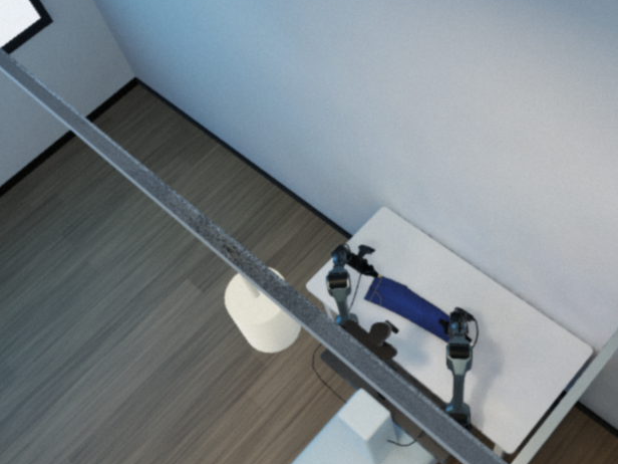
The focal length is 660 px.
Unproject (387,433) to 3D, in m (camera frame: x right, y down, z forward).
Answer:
(0.344, 0.878, 2.878)

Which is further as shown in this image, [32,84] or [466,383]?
[466,383]

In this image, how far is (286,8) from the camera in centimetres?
269.0

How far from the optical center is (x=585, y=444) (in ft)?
10.957

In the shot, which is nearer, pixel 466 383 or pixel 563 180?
pixel 563 180

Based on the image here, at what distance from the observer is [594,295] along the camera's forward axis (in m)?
2.545

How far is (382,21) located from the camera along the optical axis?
227.2cm

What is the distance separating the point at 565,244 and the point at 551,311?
567mm

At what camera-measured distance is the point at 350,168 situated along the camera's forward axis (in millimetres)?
3380

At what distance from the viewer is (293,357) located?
12.603ft

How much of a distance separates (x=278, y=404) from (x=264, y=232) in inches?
45.06

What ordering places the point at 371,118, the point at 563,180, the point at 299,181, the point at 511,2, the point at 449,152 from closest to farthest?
1. the point at 511,2
2. the point at 563,180
3. the point at 449,152
4. the point at 371,118
5. the point at 299,181

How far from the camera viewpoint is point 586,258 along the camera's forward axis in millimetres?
2403

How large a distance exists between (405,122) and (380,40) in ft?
1.293

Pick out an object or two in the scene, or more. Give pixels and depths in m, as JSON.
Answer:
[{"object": "folded navy blue cloth", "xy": [390, 289], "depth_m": 3.121}]

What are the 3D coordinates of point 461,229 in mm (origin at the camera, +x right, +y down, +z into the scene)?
(686, -11, 2960)

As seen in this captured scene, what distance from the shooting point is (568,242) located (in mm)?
2414

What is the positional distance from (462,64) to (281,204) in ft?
7.895
